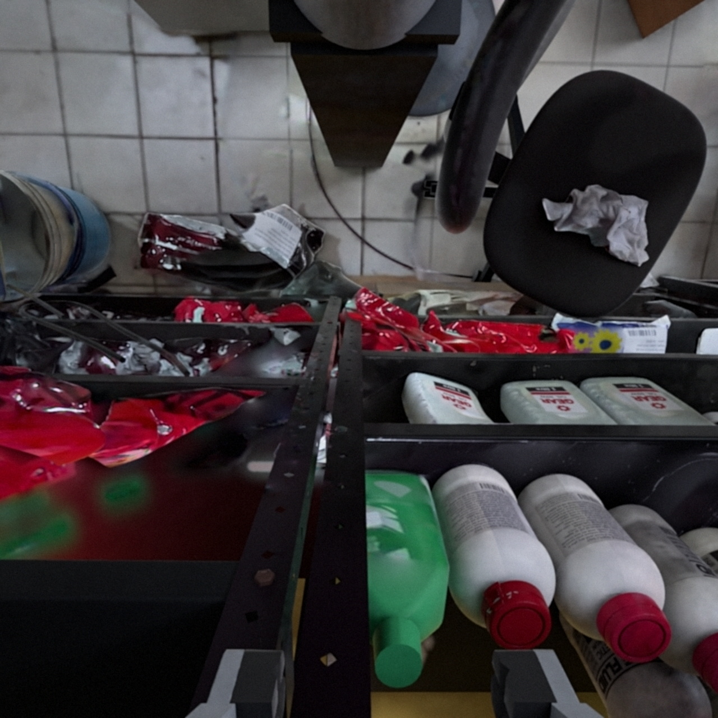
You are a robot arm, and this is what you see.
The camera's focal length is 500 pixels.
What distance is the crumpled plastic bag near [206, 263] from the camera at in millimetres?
1438 mm
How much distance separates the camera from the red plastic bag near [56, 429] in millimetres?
604 mm
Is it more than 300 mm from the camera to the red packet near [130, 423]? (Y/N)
Y
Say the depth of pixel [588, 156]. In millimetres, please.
996 mm
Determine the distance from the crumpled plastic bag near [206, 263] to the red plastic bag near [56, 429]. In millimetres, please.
911 mm
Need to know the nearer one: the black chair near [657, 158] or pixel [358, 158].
the black chair near [657, 158]
